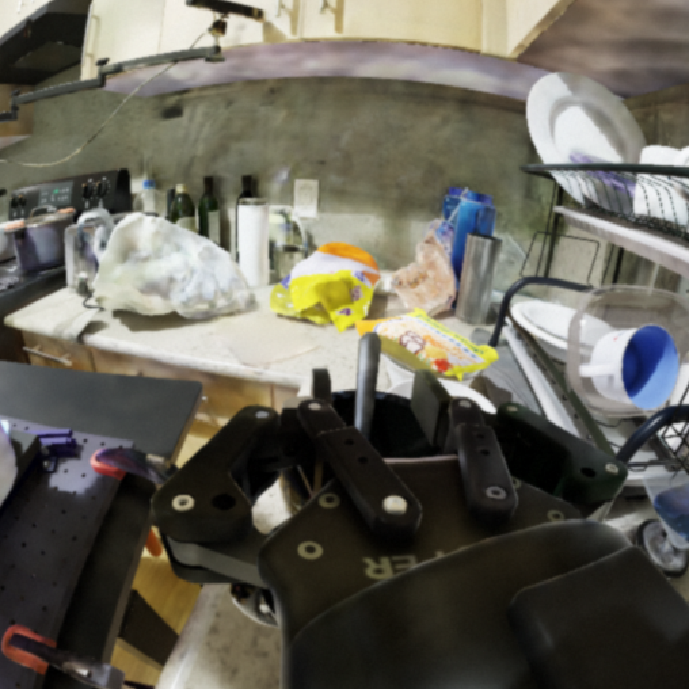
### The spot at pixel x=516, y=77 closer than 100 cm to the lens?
yep

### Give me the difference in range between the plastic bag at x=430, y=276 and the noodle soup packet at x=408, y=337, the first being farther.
about 36.3 cm

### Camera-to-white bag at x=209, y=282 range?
about 62.3 cm

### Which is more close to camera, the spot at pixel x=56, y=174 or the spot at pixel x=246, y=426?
the spot at pixel x=246, y=426

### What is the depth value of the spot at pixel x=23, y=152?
about 98.4 cm

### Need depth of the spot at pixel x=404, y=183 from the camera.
about 91.0 cm

